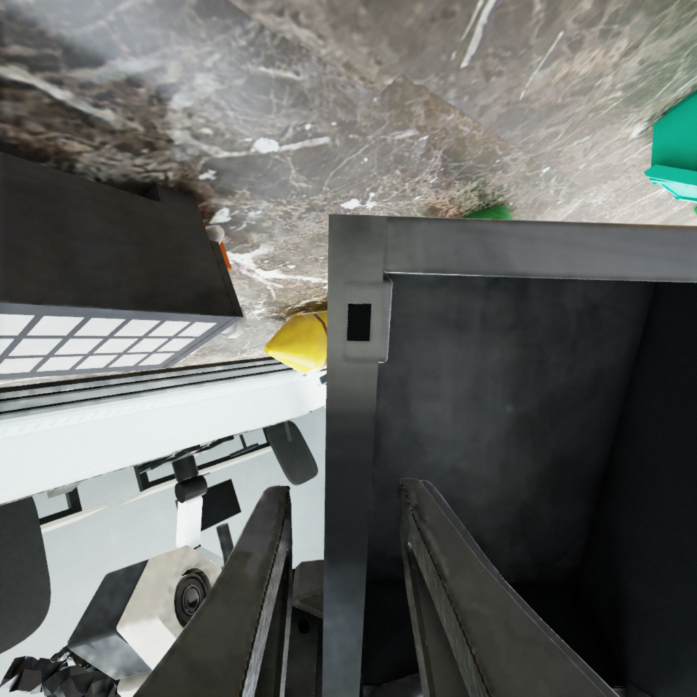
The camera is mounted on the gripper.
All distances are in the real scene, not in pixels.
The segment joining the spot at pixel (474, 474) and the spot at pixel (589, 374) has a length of 5.9 centimeters.
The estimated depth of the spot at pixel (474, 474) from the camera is 16.1 centimeters.
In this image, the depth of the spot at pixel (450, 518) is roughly 8.2 centimeters.
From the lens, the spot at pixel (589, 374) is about 14.8 centimeters away.
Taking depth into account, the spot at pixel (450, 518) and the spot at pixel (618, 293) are 10.8 centimeters apart.
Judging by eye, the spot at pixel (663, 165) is 22.6 centimeters from the camera.
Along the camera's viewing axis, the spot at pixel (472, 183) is 21.9 centimeters out.
